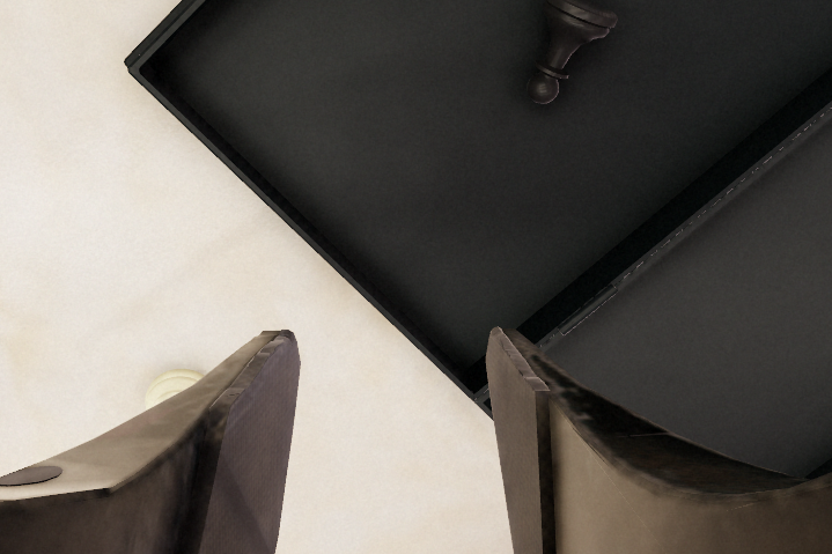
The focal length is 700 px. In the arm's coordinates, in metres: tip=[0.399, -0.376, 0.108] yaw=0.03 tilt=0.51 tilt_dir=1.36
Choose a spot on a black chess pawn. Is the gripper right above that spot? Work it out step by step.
Black chess pawn: pixel (587, 20)
Spot straight below the gripper: (352, 200)
Offset right in the picture ≈ 0.066 m
Offset up in the picture ≈ 0.055 m
Picture right, in the arm's axes = (cos(yaw), sin(yaw)) = (cos(0.03), sin(0.03)) = (1.000, 0.030)
Picture up, in the arm's axes = (-sin(yaw), cos(yaw)) = (-0.030, 1.000)
Move = offset right × picture right + offset up × picture up = 0.066 × (1.000, 0.030) + 0.055 × (-0.030, 1.000) = (0.064, 0.057) m
Goal = tip + move = (0.399, -0.376) + (0.064, 0.057) = (0.463, -0.319) m
Distance to move = √(0.064² + 0.057²) = 0.086 m
Lined up (within 0.02 m)? 0.086 ≥ 0.02, so no
